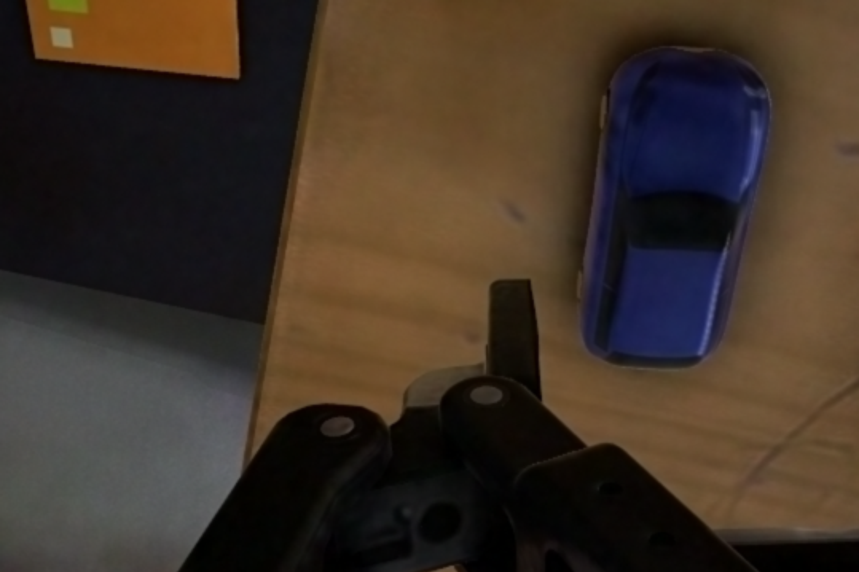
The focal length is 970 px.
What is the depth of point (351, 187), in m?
0.21
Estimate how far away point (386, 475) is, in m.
0.12
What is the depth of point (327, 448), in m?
0.11
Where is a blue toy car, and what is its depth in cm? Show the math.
Position in the image: (628, 274)
Edge pixels: (651, 369), (694, 47)
Apparent size = sqrt((694 - 651)^2 + (369 - 47)^2) = 325 px
True size ≈ 6.7 cm
Depth = focal length * true size / apparent size = 970 * 6.7 / 325 = 20.0 cm
